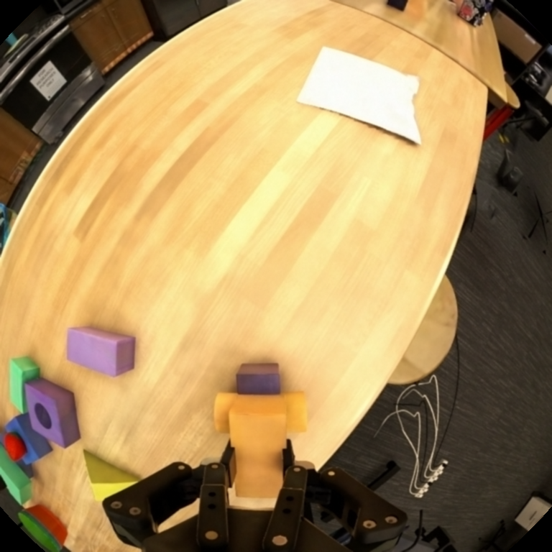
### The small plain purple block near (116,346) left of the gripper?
yes

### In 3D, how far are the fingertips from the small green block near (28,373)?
0.337 m

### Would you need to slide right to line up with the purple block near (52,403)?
no

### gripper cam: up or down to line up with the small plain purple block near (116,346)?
up

